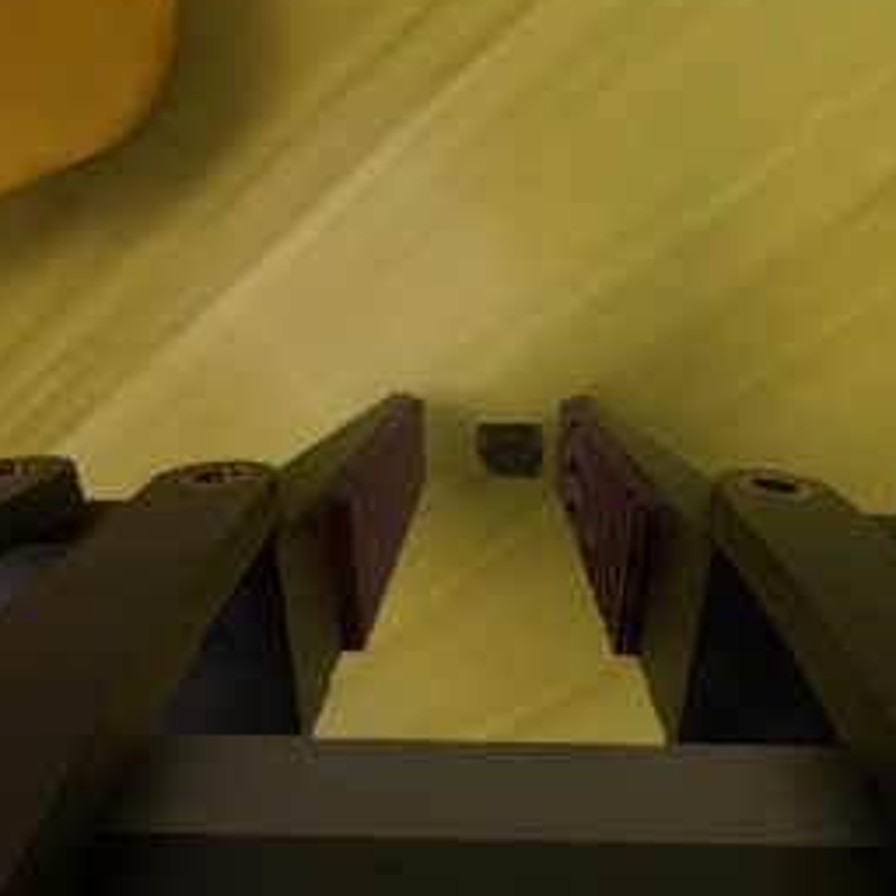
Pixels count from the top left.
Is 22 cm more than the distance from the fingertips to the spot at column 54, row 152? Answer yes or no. yes
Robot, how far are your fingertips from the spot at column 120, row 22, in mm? 109 mm
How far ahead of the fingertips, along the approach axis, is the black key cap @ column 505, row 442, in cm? 1.5 cm
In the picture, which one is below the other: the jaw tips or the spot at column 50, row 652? the spot at column 50, row 652
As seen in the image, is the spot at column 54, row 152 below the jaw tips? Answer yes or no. no
